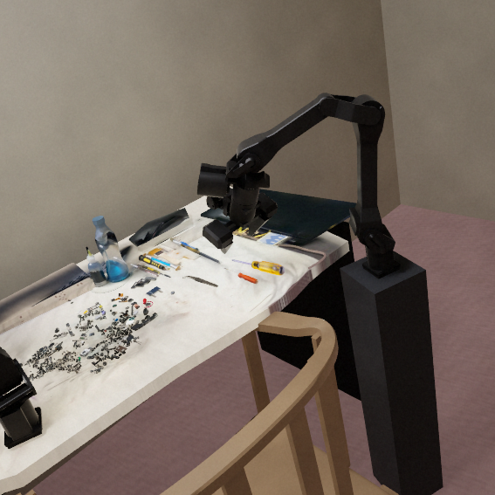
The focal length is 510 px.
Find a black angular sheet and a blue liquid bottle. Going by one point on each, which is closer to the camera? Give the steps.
Black angular sheet: pixel (139, 238), depth ≈ 151.9 cm
Blue liquid bottle: pixel (101, 240), depth ≈ 133.1 cm
Depths: 133.1 < 151.9
Closer: blue liquid bottle
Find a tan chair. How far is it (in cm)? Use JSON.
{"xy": [290, 461], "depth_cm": 112.2}
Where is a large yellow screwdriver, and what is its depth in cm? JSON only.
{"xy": [271, 268], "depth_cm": 125.0}
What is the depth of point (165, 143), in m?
1.872
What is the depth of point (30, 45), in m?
1.494
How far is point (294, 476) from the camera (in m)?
1.088
